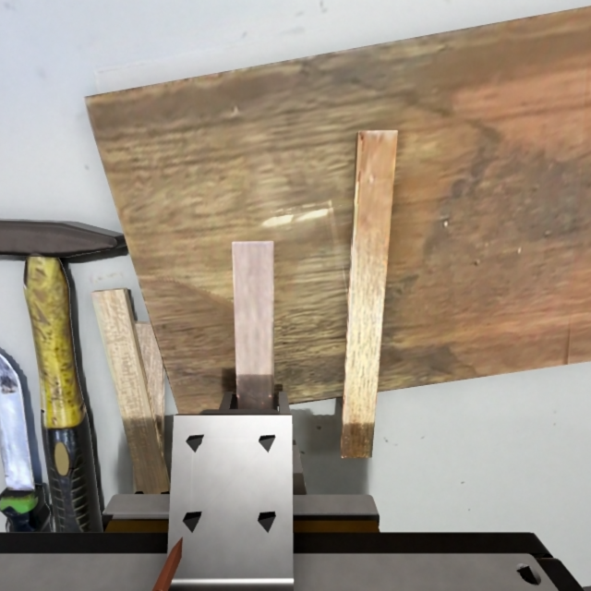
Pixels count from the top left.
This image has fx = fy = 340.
### I need to line up with the wood strip near x=361, y=389. How far sideways? Give it in centimeters. Count left as positive.
-6.5

### I need to line up with the yellow handled hammer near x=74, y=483. How far sideways? Give it in centimeters. Count left as positive.
13.0

### I need to line up with the green black knife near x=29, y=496. How far sideways? Give it in centimeters. Count left as positive.
17.0

### How far is the yellow handled hammer from the tool's pointing line, up or down, in the wrist camera image? Give it in centimeters. Positive means down.
8.6

### Range to the green black knife? Give it in centimeters.
24.7

### What's the approach distance from the fingertips to the yellow handled hammer? Give it in centimeters.
3.6

